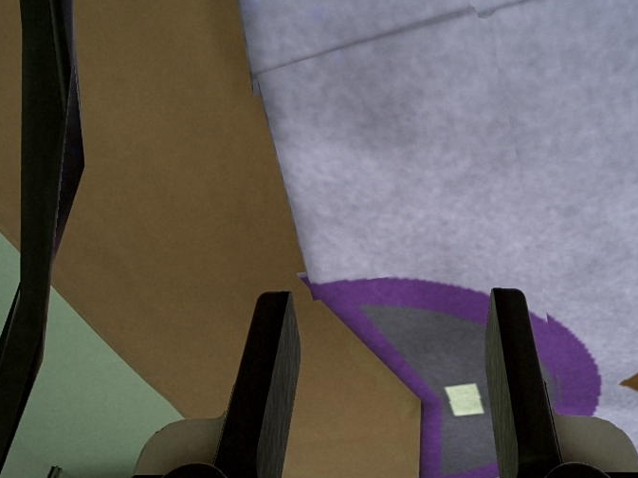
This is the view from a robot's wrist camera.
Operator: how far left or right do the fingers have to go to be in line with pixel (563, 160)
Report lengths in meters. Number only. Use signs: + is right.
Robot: 0.042
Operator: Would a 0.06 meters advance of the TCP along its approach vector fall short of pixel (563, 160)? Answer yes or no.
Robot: no
